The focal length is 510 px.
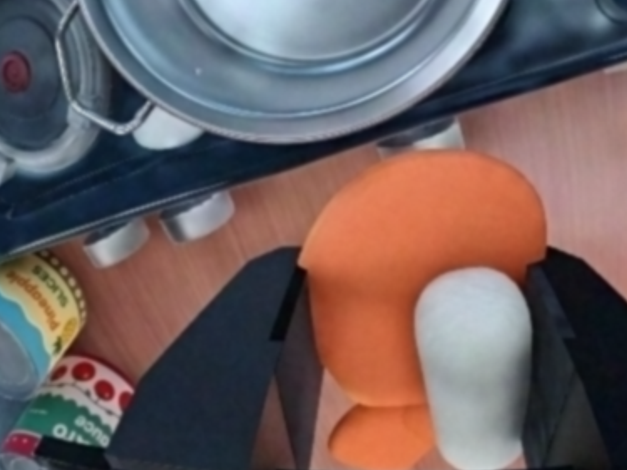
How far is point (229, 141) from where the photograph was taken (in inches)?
6.10

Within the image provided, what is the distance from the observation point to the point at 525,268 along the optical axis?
0.071m

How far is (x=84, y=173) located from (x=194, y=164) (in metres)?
0.048

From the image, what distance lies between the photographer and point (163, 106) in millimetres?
108

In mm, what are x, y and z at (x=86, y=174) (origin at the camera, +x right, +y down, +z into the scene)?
(-84, -22, 174)

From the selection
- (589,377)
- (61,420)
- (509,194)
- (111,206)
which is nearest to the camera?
(589,377)

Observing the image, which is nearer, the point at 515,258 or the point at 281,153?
the point at 515,258

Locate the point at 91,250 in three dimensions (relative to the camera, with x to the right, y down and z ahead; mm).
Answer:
(-92, 6, 196)

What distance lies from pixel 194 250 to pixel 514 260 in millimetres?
183

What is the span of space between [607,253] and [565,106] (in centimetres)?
7.3

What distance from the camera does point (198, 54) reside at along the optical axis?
0.123 m

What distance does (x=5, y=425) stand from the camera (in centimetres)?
29.9

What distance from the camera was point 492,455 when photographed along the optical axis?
0.232ft

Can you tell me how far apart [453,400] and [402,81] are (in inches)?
2.52

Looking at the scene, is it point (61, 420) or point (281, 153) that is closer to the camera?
point (281, 153)

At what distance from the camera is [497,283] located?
0.062 m

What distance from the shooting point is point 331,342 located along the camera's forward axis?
8.0cm
